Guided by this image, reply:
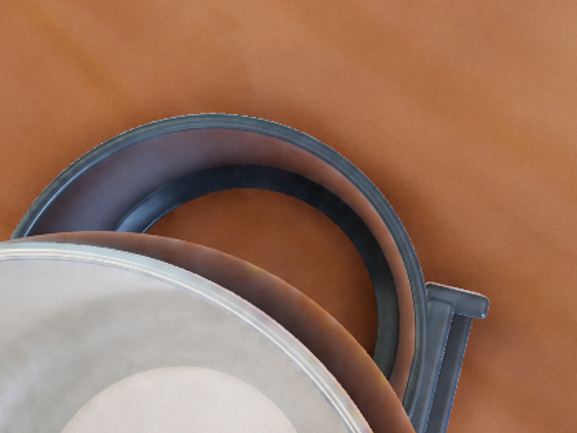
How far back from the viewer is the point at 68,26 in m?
0.193

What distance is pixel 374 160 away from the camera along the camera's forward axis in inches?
7.11

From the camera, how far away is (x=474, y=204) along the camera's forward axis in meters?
0.177

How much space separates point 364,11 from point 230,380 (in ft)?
0.291

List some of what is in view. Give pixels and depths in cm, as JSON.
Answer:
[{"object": "dark grey plastic ring", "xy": [408, 329], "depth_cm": 15.8}]

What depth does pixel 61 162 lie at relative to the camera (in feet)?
0.627

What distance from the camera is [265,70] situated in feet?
0.609

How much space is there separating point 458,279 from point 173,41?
3.09 inches

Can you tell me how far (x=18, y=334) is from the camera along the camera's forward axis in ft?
0.409

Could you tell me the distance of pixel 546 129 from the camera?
0.175 metres

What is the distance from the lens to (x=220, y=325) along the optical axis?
12.9 centimetres

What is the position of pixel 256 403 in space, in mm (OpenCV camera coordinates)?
(-4, 27, 129)

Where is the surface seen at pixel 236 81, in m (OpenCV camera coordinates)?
(-0.010, -0.029, 0.186)
